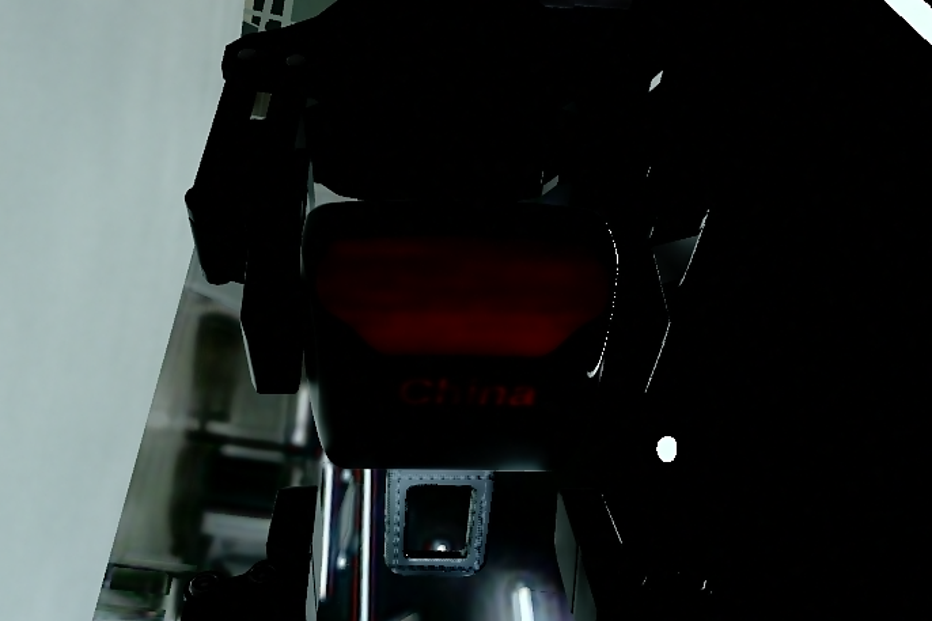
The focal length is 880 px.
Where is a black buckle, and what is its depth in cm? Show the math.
Location: (391, 317)
Endpoints: (308, 387), (599, 387)
Apparent span = 599 - 308 = 291 px
Real span ≈ 4.6 cm
Distance from the camera = focal length × real span / apparent span = 880 × 4.6 / 291 = 13.9 cm
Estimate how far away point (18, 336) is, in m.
0.539
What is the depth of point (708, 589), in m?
0.151
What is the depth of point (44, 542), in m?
0.715
